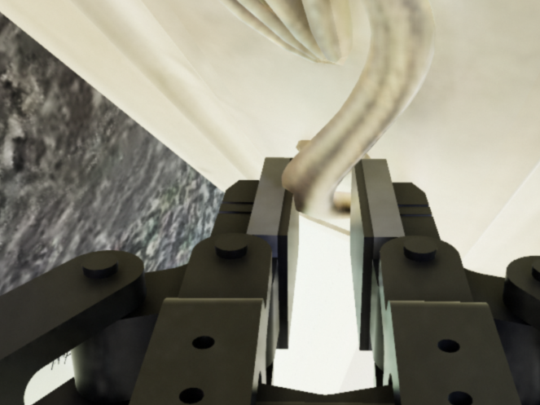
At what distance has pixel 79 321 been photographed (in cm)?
10.1

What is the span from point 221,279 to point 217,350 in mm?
24

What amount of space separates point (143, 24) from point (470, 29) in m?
0.100

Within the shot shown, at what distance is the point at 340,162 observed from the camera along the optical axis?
0.118 meters

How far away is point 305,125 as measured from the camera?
17.7 cm

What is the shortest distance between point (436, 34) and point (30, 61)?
0.971 feet

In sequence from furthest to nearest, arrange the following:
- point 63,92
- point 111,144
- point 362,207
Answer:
point 111,144 → point 63,92 → point 362,207

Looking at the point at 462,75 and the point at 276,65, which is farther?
the point at 276,65

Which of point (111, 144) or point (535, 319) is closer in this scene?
point (535, 319)

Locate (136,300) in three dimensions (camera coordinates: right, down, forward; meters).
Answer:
(-0.019, 0.014, 0.109)

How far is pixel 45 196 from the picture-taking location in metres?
0.414

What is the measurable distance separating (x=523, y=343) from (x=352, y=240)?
52 millimetres

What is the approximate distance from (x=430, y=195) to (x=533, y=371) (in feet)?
0.304

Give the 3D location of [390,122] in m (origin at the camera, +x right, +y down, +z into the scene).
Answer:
(0.017, -0.011, 0.106)

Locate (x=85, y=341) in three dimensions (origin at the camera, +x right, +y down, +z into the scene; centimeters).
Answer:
(-2.6, 2.0, 10.9)

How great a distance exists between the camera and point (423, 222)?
0.437 ft

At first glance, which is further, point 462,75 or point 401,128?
point 401,128

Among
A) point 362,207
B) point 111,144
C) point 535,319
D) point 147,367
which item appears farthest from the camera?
point 111,144

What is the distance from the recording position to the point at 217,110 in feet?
0.766

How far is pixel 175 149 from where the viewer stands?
1.093 feet

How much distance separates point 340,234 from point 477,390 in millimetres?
318

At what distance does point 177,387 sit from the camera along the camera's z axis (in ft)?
0.257

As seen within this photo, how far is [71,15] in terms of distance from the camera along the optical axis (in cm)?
17.0
